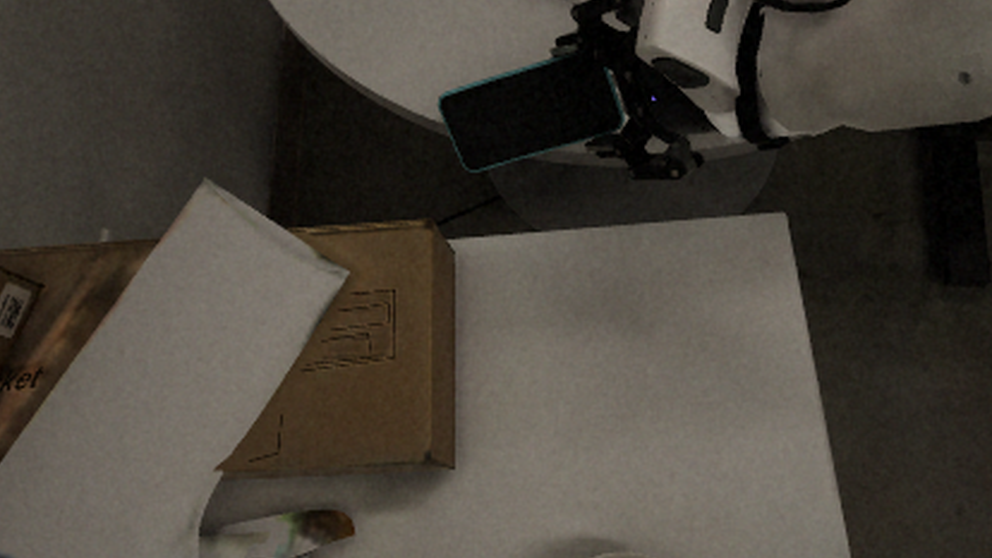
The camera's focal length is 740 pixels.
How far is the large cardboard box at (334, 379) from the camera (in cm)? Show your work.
Real size ≈ 18.6 cm
Endpoints: (334, 225), (334, 475)
Apparent size = 475 − 225 = 250 px
Depth = focal length × real size / apparent size = 740 × 18.6 / 250 = 55.1 cm
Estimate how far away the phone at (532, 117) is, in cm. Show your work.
Real size ≈ 7.0 cm
Endpoints: (518, 69), (544, 153)
Apparent size = √((544 − 518)² + (153 − 69)²) = 88 px
Depth = focal length × real size / apparent size = 740 × 7.0 / 88 = 58.9 cm
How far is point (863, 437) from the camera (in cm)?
127.2
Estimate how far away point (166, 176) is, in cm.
107.8
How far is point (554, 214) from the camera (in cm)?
142.5
